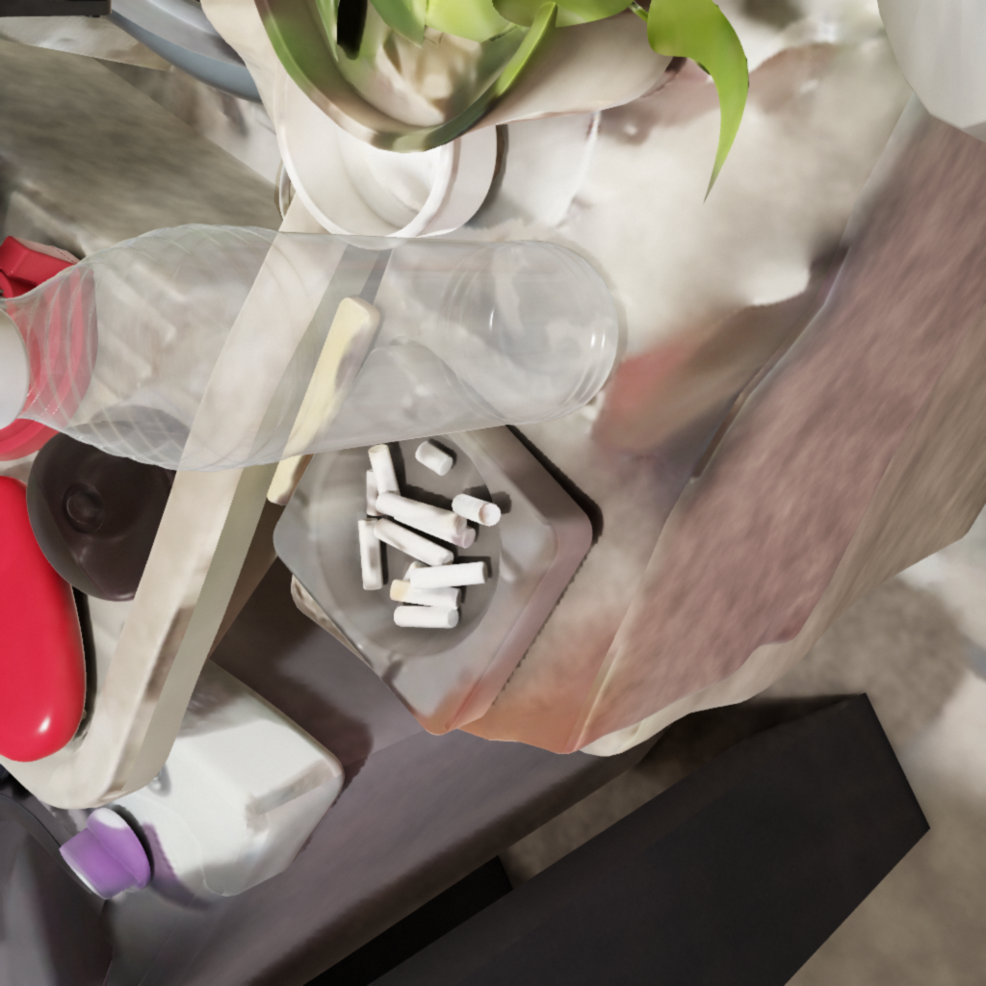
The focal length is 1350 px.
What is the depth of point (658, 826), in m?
1.030
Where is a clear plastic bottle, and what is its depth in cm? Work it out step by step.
Pixel: (370, 341)
Edge pixels: (296, 232), (329, 451)
Apparent size = sqrt((329 - 296)^2 + (451 - 232)^2) = 221 px
Physical size ≈ 5.4 cm
Distance = focal length * physical size / apparent size = 1350 * 5.4 / 221 = 33.0 cm
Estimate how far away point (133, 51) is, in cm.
83.2
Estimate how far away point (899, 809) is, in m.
1.261
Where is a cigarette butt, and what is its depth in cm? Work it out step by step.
Pixel: (400, 591)
Edge pixels: (391, 589), (461, 599)
Apparent size = sqrt((461 - 391)^2 + (599 - 589)^2) = 71 px
Physical size ≈ 2.5 cm
Distance = focal length * physical size / apparent size = 1350 * 2.5 / 71 = 47.5 cm
